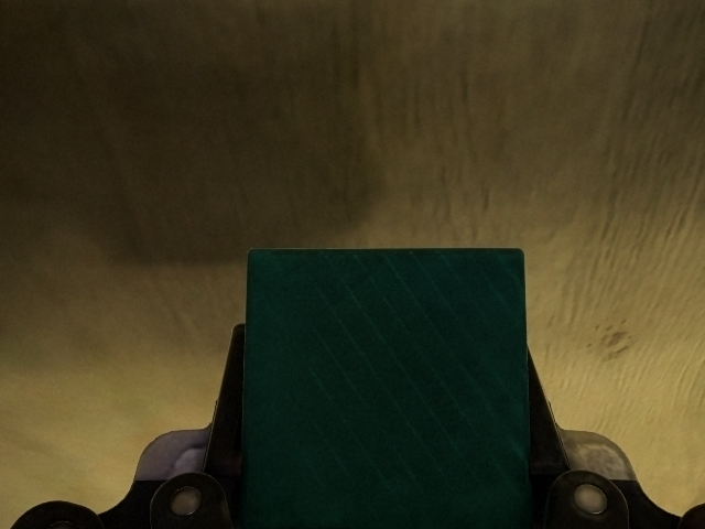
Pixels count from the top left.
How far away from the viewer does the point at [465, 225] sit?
19.4 cm, roughly.

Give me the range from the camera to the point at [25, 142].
About 16.9 cm from the camera.

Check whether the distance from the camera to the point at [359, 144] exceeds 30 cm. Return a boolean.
false

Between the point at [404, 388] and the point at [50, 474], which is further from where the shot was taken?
I'd go with the point at [50, 474].

